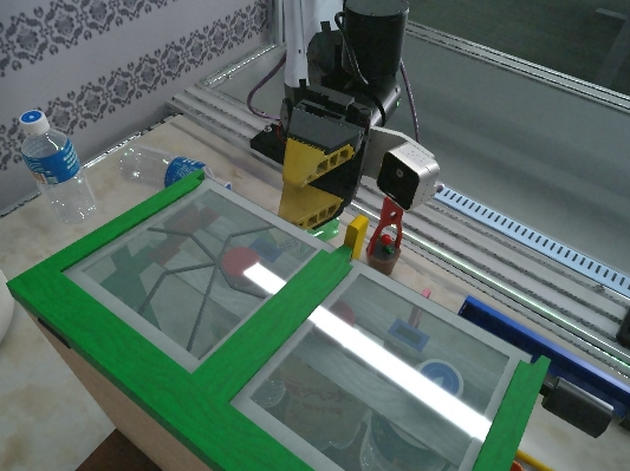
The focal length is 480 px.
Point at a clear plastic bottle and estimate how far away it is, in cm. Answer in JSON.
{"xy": [65, 187], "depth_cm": 66.0}
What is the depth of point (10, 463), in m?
0.498
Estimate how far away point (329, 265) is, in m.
0.329
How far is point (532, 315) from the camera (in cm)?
62.7
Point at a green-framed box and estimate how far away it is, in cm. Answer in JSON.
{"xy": [105, 351], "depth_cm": 26.5}
